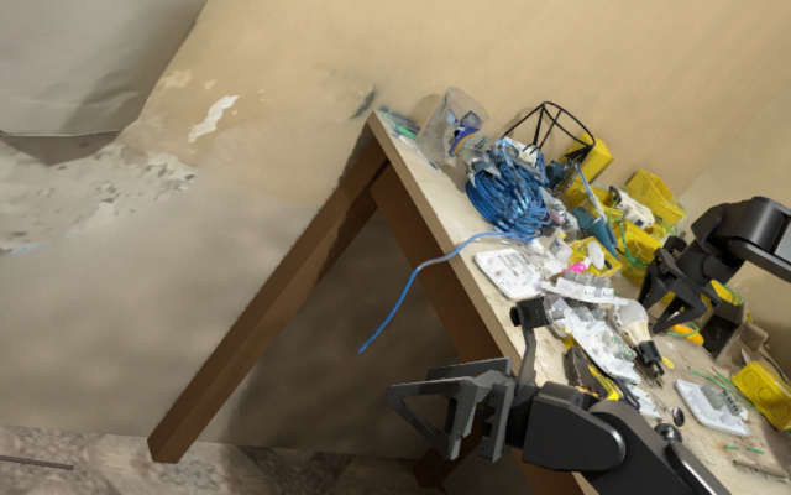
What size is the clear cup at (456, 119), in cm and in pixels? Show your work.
Actual span: about 11.5 cm
Opposite edges: (430, 160), (472, 97)
Span in the image = sqrt((472 - 430)^2 + (160 - 97)^2) = 76 px
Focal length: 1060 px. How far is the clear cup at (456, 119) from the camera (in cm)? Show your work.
Depth = focal length * actual span / span in the image = 1060 * 11.5 / 76 = 160.4 cm
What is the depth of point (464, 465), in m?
2.32
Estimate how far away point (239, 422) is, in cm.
198.9
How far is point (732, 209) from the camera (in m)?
1.44
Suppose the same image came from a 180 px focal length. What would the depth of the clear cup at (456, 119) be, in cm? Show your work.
Depth = focal length * actual span / span in the image = 180 * 11.5 / 76 = 27.2 cm
